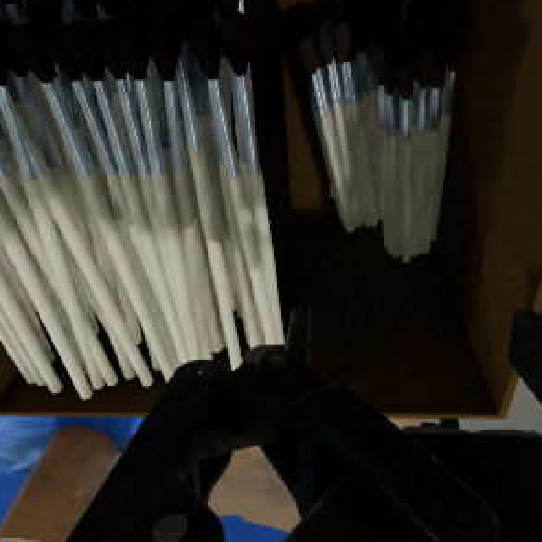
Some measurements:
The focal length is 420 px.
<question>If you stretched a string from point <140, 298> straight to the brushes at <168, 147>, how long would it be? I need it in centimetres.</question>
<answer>That's roughly 8 cm.</answer>
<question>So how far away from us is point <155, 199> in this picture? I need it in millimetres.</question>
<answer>Estimated at 187 mm.</answer>
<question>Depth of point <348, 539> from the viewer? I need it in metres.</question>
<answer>Somewhere near 0.07 m.</answer>
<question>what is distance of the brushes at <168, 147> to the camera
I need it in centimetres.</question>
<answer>I'd estimate 18 cm.</answer>
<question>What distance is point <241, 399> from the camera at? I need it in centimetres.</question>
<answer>Close to 11 cm.</answer>
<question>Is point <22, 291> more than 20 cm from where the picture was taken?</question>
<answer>yes</answer>
